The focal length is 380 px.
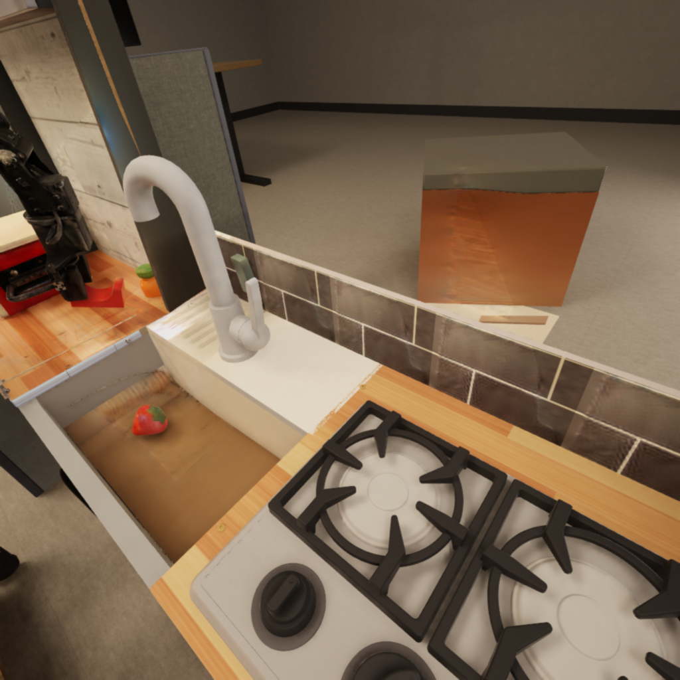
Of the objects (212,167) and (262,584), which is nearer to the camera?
(262,584)

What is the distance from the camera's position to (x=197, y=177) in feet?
3.35

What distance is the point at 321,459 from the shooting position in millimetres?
324

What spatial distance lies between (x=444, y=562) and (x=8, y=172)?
0.52m

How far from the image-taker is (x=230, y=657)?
240 mm

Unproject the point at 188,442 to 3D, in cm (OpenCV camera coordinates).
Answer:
(-20.1, 13.7, 51.2)

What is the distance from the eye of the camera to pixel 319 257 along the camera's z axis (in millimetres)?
1824

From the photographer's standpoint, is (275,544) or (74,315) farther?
(74,315)

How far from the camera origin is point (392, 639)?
0.23 metres

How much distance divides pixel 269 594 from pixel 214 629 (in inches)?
1.85

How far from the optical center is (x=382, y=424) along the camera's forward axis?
332 mm

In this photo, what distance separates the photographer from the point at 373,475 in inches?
12.15

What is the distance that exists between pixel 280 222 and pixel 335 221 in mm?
318

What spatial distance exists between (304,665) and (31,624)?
84.2cm

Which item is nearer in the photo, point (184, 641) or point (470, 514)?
point (470, 514)

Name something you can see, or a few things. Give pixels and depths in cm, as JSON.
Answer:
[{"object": "knob", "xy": [279, 604], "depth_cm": 23.1}, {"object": "red strawberry", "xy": [145, 414], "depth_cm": 49.9}, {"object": "red arch block", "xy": [109, 296], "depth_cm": 51.2}, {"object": "tap lever", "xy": [261, 337], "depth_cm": 41.6}, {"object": "tap spout", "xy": [185, 190], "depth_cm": 35.0}]

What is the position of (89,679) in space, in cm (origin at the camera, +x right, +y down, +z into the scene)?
(-43.1, 58.5, 66.2)

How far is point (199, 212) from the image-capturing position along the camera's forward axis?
1.183 ft
